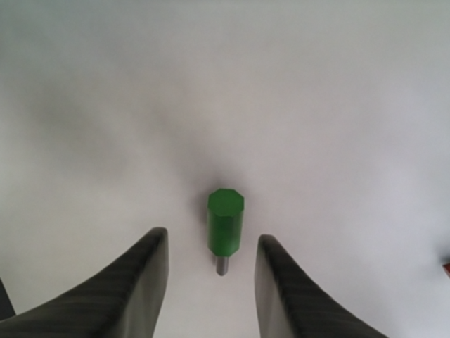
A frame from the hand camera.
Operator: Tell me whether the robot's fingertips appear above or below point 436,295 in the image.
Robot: The robot's fingertips appear above point 436,295 in the image.
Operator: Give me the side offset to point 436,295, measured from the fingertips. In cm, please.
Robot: Looks like 11.8cm right.
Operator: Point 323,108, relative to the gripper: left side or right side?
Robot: Right, I think.
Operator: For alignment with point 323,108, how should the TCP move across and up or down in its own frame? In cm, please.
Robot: Go 4.0cm right and 5.3cm up.
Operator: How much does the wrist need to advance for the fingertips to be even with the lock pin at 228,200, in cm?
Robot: 0.7cm or so.
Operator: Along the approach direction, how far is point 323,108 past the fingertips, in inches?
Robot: About 0.3in along the axis.
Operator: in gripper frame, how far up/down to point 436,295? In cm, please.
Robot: Go 4.9cm down.
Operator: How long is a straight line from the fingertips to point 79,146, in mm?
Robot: 65mm away.
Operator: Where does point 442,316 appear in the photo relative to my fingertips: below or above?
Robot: In the photo, point 442,316 is below the fingertips.
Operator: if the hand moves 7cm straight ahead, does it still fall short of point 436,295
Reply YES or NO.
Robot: NO.
